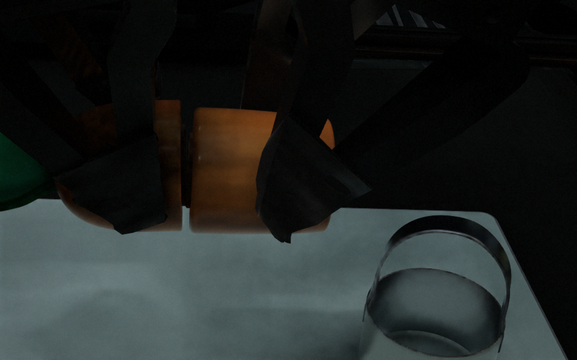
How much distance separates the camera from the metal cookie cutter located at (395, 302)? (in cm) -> 39 cm.
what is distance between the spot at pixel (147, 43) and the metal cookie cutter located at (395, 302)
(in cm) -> 22 cm.
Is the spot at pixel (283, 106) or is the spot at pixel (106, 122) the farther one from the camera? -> The spot at pixel (106, 122).
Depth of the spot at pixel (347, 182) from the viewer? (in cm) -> 23 cm.
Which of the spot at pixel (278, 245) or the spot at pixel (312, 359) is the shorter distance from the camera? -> The spot at pixel (312, 359).
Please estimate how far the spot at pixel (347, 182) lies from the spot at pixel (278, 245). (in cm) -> 23 cm.
